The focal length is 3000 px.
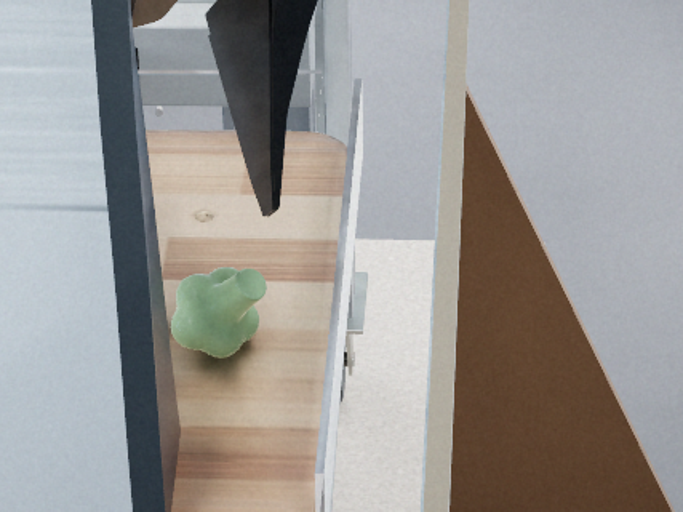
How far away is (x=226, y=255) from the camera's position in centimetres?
111.8

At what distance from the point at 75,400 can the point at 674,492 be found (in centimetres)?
92.6

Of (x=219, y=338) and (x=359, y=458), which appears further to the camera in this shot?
(x=359, y=458)

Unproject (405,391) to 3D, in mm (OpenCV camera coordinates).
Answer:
(41, 87, 1926)

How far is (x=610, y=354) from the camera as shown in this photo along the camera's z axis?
1.958 metres

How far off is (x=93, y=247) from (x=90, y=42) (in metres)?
0.072

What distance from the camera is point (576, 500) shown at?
4.363ft

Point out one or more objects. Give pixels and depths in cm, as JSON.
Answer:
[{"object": "green vegetable", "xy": [203, 304], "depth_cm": 105.3}]

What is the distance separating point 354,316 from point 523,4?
0.581 m

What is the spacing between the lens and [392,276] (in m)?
2.039

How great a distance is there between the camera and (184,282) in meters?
1.058

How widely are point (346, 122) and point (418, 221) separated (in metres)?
0.335

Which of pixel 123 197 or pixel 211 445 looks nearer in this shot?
pixel 123 197

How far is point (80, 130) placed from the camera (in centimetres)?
90.5

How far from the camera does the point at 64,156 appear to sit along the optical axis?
91.0 cm

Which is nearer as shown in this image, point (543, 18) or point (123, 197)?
point (123, 197)

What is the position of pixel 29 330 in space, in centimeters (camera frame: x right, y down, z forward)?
(-9.8, 2.3, 94.6)

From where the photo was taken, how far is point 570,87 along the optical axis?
88.64 inches
